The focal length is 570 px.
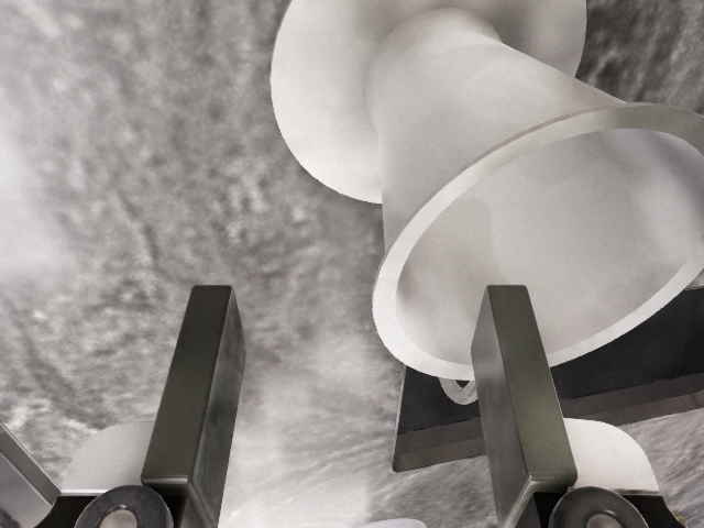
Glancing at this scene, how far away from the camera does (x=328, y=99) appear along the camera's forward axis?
0.515ft

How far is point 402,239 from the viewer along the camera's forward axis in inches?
3.69

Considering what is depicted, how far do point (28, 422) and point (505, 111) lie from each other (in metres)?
0.237

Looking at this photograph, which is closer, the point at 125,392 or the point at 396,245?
the point at 396,245

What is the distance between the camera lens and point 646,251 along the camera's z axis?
12.5 cm

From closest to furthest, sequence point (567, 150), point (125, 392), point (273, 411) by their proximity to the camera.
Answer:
point (567, 150) → point (125, 392) → point (273, 411)

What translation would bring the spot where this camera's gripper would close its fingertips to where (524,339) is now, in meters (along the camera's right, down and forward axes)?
(0.027, 0.003, -0.019)

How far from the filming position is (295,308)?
0.225 meters

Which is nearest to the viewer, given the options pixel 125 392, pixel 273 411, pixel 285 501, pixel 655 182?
pixel 655 182

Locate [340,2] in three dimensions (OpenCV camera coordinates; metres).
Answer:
(-0.003, -0.064, 0.139)

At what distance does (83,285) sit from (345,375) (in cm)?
12.5

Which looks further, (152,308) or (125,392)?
(125,392)

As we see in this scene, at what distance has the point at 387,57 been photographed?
14.5cm

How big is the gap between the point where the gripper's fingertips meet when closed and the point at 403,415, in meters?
0.340

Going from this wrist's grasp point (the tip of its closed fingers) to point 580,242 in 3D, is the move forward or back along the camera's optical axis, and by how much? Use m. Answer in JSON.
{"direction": "forward", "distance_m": 0.026}

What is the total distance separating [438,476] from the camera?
383 millimetres

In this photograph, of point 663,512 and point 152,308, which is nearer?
point 663,512

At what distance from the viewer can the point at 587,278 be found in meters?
0.135

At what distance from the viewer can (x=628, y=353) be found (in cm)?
47.2

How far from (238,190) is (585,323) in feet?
0.353

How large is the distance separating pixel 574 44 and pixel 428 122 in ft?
0.264

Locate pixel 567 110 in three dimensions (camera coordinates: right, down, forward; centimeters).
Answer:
(3.5, -2.5, 9.1)

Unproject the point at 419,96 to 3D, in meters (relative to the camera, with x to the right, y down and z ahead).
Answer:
(0.014, -0.035, 0.120)

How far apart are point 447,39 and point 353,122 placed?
1.53 inches

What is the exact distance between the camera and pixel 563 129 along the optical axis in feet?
0.277

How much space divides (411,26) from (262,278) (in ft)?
0.342

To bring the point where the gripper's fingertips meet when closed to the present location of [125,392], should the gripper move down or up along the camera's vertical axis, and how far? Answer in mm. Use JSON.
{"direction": "down", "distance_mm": 45}
